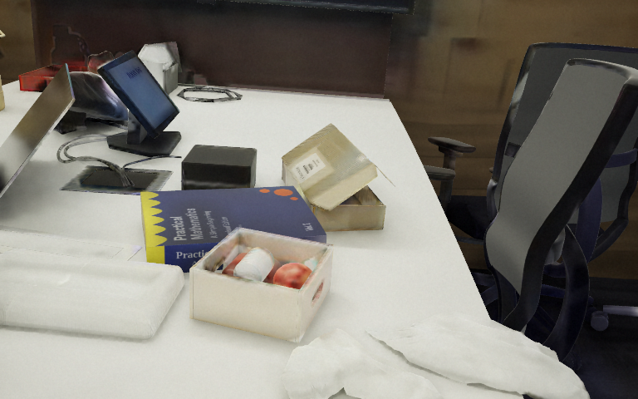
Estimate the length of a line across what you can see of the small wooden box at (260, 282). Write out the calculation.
Actual span ≈ 16.9 cm
Opposite edges: (189, 270), (326, 295)
Span in the image = √((326 - 189)² + (295 - 270)²) = 139 px
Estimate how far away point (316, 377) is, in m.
0.553
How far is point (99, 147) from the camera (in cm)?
127.5
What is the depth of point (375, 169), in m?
0.899
